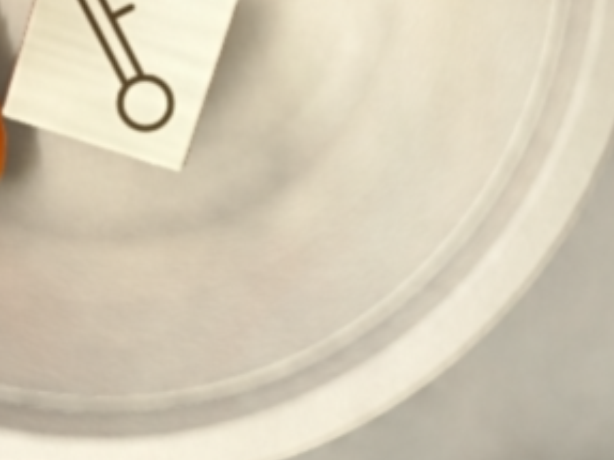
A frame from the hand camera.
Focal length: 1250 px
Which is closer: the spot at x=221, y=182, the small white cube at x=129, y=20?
the small white cube at x=129, y=20
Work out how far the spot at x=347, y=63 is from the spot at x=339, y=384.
6.9 centimeters
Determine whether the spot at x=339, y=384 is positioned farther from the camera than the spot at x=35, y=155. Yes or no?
no
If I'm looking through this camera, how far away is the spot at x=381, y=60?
22.9 centimeters
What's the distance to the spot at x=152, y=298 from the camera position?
21.7 centimeters
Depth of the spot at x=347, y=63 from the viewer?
23.4 centimeters
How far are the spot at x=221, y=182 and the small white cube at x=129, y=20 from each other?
4.8 centimeters
